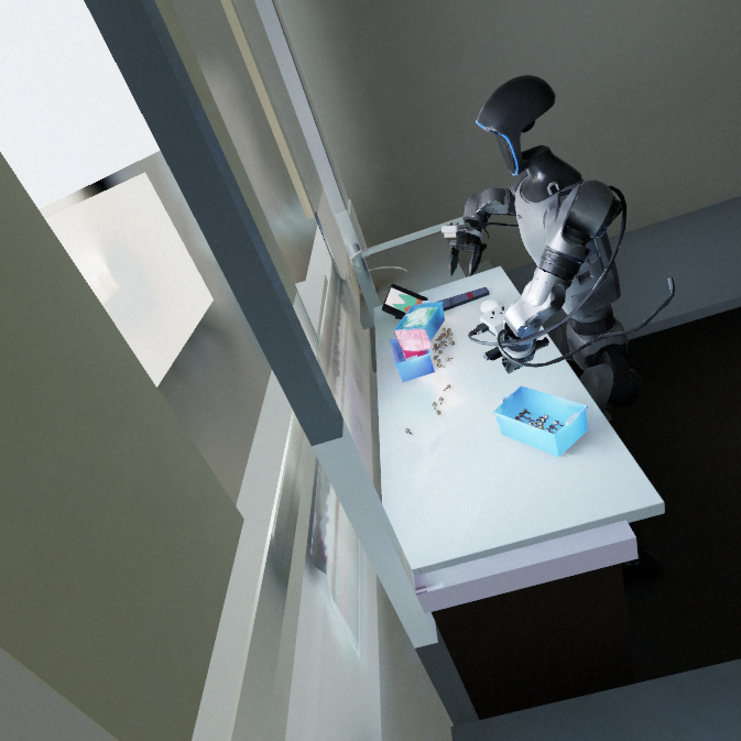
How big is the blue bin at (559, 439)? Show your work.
Real size ≈ 15.9 cm
Edge pixels: (498, 406), (582, 434)
Size in pixels = √((582 − 498)² + (434 − 406)²) = 89 px
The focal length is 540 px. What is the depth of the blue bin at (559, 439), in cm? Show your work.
Depth = focal length × real size ÷ size in pixels = 540 × 15.9 ÷ 89 = 96.5 cm
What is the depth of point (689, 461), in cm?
181.6
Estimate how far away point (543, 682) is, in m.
1.13
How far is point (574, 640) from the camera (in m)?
1.05
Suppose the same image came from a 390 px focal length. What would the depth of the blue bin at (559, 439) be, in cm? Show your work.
Depth = focal length × real size ÷ size in pixels = 390 × 15.9 ÷ 89 = 69.7 cm
